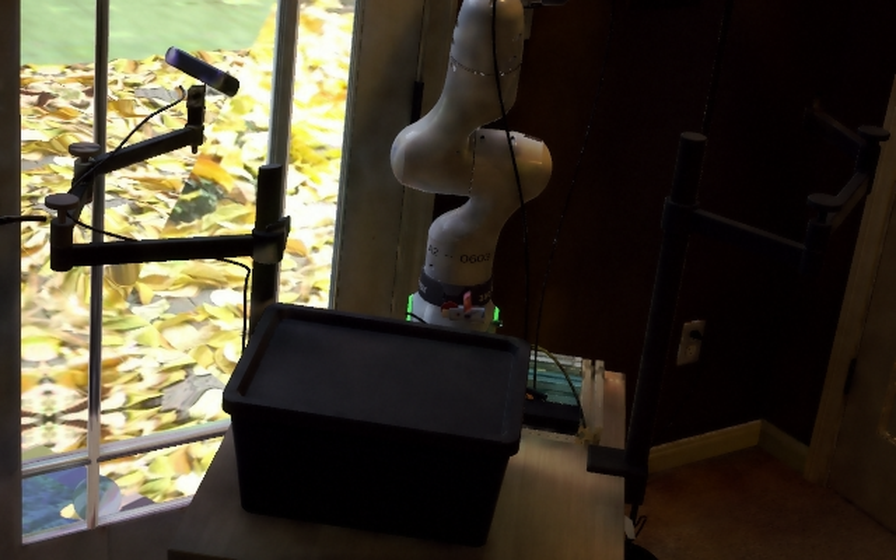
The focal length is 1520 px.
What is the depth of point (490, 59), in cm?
225.3
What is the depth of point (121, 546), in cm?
298.0
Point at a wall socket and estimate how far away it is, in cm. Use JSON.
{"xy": [688, 346], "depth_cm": 367.6}
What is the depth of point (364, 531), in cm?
212.1
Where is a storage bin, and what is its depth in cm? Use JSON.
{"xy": [317, 485], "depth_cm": 209.0}
